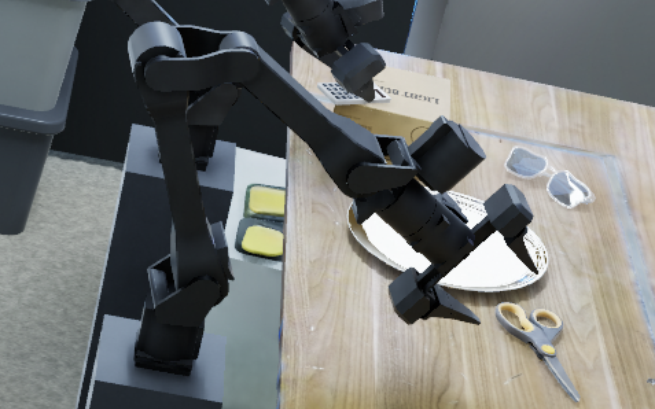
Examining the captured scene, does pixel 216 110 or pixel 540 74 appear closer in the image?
pixel 216 110

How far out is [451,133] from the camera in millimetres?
2447

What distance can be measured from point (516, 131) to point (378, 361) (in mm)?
743

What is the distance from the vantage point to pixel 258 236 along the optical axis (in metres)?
3.99

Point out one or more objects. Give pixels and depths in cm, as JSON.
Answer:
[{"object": "sunglasses", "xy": [523, 157], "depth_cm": 315.2}]

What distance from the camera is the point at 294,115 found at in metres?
2.40

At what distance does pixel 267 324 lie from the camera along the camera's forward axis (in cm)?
400.3

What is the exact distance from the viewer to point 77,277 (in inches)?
172.53

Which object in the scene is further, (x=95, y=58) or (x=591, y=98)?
(x=95, y=58)

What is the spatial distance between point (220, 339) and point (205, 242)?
7.48 inches

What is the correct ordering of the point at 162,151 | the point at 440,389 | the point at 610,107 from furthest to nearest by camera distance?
the point at 610,107 → the point at 440,389 → the point at 162,151

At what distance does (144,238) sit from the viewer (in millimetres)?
2961

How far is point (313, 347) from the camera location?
2.63m

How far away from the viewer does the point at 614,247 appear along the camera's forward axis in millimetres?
3023

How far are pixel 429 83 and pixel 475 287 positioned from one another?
1.380 feet

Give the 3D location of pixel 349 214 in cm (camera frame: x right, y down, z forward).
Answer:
(2.8, 1.3, 290.3)

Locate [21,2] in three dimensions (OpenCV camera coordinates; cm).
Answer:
(-56.2, -37.2, 421.7)

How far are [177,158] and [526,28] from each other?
7.846ft
